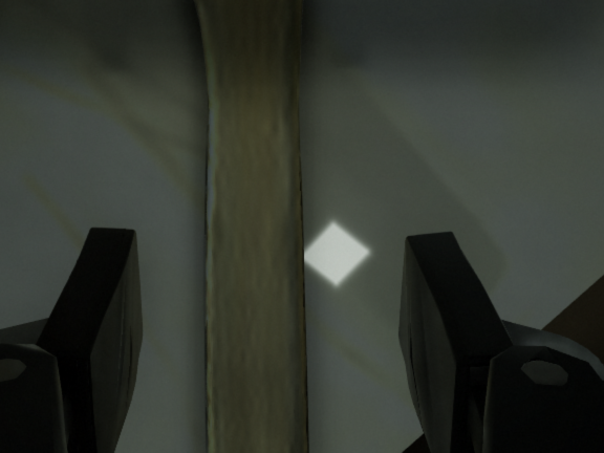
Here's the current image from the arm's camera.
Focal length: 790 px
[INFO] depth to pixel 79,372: 3.6 inches
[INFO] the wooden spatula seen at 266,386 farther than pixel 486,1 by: 1.2 inches
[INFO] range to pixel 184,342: 8.0 inches
